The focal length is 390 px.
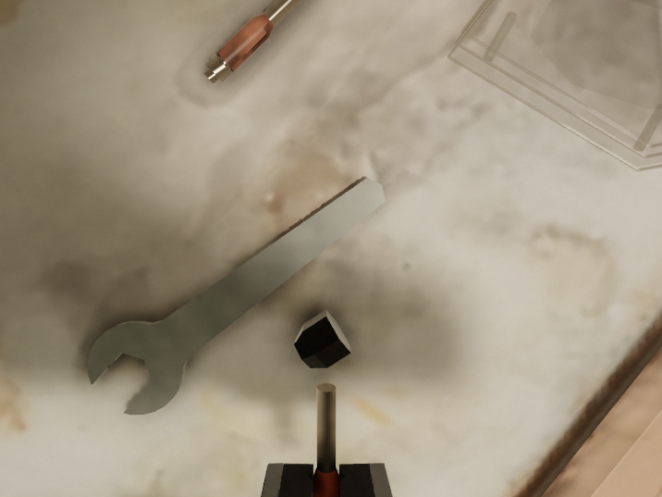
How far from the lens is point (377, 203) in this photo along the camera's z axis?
0.158m

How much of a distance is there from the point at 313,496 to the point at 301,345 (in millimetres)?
49

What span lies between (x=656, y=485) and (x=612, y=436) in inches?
0.81

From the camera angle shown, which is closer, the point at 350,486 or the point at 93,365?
the point at 350,486

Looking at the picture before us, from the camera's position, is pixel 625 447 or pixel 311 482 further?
pixel 625 447

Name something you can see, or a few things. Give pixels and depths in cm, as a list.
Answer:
- large grey wrench [206, 323]: 16.1 cm
- small black nut [320, 334]: 14.8 cm

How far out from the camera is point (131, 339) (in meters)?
0.162

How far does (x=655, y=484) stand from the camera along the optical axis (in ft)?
0.514

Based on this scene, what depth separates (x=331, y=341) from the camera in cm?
14.6

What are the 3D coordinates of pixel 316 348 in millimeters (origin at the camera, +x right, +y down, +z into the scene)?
(-6, 37, 147)

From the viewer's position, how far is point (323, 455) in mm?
121

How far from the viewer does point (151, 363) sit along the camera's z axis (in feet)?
0.534

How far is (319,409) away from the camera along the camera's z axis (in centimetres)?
12.1

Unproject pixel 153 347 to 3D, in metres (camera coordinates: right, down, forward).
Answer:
(-0.074, 0.041, 0.162)

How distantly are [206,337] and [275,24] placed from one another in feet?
0.418

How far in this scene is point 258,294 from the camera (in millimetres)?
161
